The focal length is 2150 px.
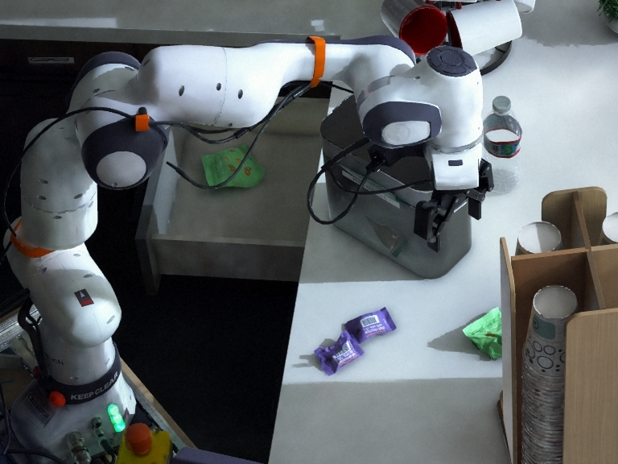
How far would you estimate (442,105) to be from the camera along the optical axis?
119.54 inches

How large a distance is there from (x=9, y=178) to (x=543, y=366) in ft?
2.617

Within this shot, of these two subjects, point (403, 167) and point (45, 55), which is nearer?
point (403, 167)

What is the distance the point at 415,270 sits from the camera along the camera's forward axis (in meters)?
3.492

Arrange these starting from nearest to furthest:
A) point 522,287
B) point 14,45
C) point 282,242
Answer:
1. point 522,287
2. point 282,242
3. point 14,45

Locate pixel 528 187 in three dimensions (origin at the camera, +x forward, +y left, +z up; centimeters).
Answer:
(360.6, -36.7, 7.5)

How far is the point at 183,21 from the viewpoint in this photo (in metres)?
3.932

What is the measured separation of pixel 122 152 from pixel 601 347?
698 mm

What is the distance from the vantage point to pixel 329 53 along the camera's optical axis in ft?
10.141

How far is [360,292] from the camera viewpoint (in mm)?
3486

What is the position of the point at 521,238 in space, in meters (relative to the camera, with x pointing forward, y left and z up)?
(2.971, -0.293, -0.008)

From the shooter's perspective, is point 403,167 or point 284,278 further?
point 284,278

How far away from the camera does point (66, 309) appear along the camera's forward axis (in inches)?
123.88

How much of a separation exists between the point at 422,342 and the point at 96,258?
122.8 centimetres

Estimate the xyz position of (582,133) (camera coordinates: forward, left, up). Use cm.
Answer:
(367.6, -46.5, 16.8)

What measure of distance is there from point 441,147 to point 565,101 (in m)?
0.687

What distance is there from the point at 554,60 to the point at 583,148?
21.8cm

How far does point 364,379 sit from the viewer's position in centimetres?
337.2

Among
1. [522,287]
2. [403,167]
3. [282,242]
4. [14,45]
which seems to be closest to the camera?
[522,287]

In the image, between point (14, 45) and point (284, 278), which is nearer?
point (284, 278)

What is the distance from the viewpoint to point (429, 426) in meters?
3.304

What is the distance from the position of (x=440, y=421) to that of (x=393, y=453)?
0.092m

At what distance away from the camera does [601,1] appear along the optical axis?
3882mm
